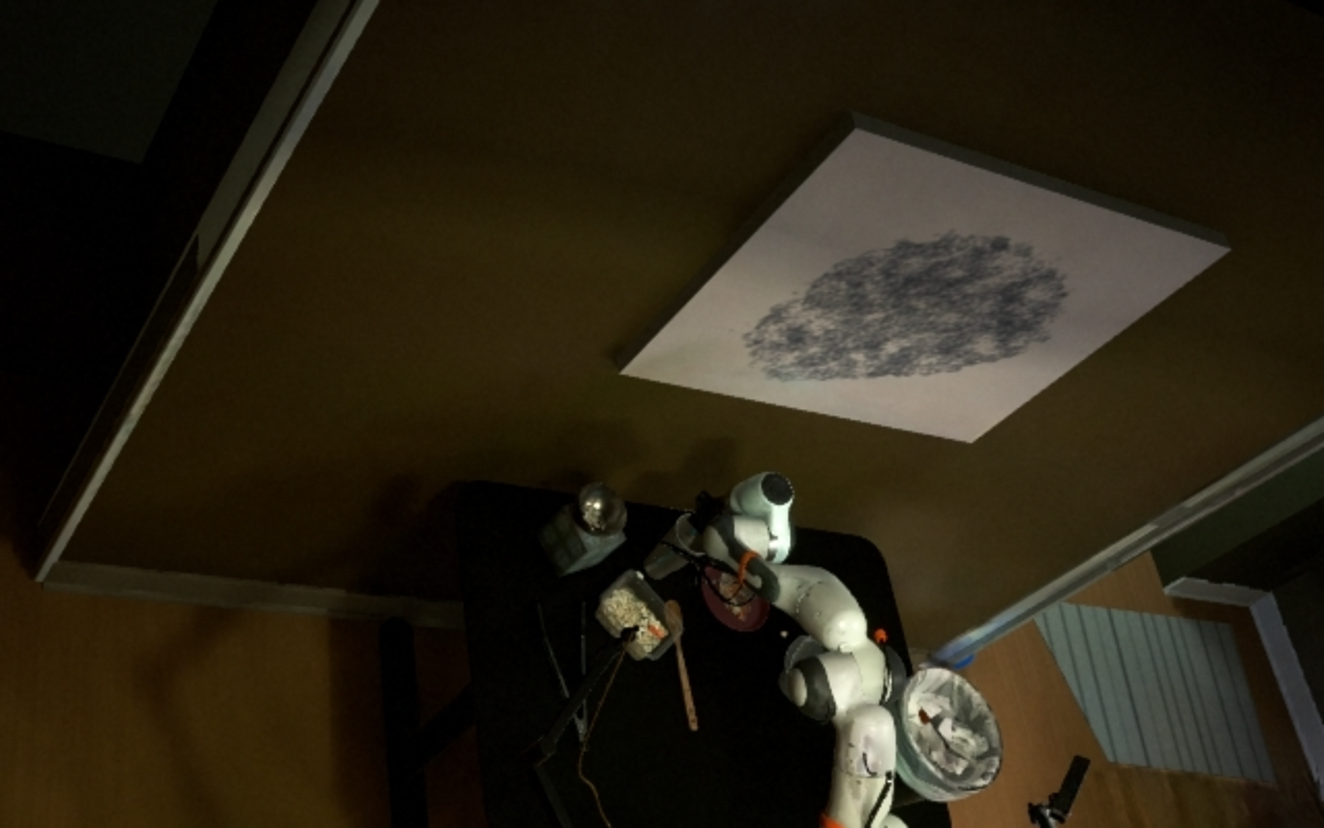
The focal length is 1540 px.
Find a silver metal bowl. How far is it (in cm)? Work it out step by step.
Pixel: (596, 493)
Opposite edges: (579, 490), (620, 531)
Size in pixels = √((620 - 579)² + (531 - 490)²) = 58 px
Real size ≈ 12.4 cm
Depth = focal length · real size / size in pixels = 1540 · 12.4 / 58 = 329.2 cm
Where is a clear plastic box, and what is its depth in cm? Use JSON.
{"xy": [642, 595], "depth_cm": 338.8}
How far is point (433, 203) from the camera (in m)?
2.557
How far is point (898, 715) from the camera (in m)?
3.302
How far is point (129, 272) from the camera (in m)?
4.011
